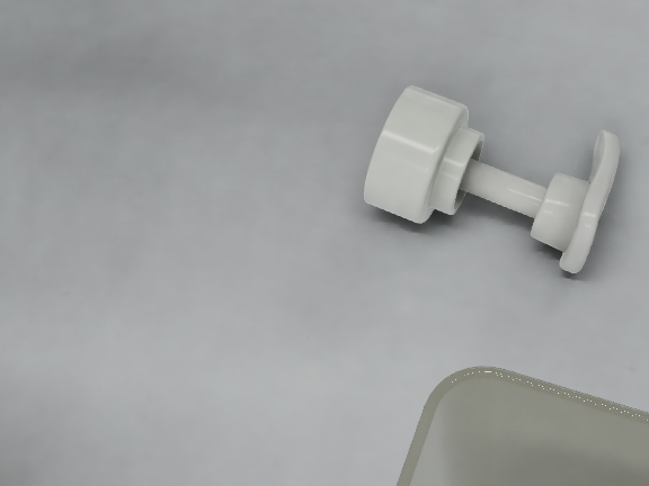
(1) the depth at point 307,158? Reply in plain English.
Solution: Point 307,158 sits about 0.357 m away.
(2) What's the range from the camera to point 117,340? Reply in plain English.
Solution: Point 117,340 sits about 0.327 m away.
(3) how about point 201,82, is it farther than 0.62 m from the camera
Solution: No.
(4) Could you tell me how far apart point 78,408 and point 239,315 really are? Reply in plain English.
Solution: My estimate is 0.050 m.
